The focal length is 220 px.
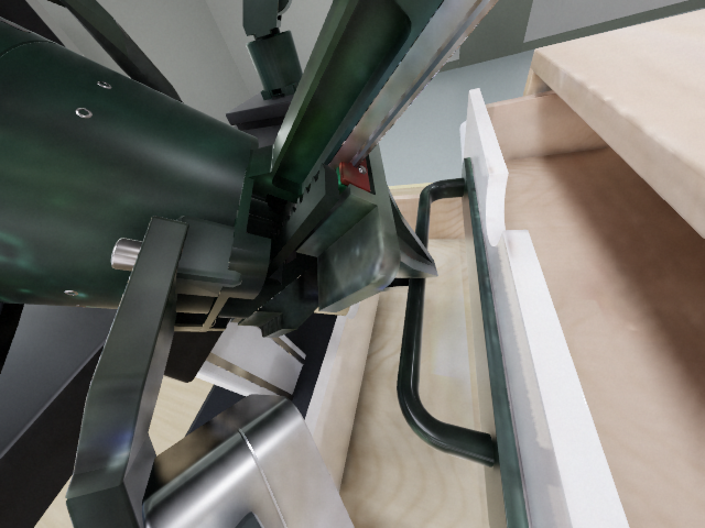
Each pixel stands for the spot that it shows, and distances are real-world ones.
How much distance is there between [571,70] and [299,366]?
2.738 feet

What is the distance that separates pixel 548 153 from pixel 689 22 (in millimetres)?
84

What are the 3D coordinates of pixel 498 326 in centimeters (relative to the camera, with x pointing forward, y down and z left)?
(8.3, 2.3, -5.4)

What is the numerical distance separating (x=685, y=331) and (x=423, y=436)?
0.411 ft

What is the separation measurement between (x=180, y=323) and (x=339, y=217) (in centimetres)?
6.0

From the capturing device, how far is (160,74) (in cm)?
5.5

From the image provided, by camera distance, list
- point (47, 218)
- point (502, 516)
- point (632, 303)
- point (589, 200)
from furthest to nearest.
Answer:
1. point (589, 200)
2. point (632, 303)
3. point (502, 516)
4. point (47, 218)

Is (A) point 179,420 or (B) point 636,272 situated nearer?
(B) point 636,272

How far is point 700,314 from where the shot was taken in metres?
0.099

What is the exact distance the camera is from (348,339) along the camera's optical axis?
172 millimetres

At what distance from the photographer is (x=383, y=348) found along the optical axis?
22.5cm

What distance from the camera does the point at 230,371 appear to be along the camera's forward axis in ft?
1.594

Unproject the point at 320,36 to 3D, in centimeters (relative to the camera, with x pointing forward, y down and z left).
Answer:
(3.7, -3.8, 0.5)

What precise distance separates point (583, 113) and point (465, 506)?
23.9cm

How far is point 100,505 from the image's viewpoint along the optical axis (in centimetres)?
2.8

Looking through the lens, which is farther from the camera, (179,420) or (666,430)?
(179,420)

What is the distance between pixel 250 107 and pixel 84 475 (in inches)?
15.26

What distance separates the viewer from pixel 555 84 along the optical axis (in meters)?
0.139

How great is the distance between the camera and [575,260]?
130mm

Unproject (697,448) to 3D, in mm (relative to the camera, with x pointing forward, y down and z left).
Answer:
(76, 63, -117)

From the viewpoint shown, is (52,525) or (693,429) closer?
(693,429)

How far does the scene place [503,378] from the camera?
7.2 centimetres

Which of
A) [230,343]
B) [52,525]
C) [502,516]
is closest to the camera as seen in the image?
[502,516]
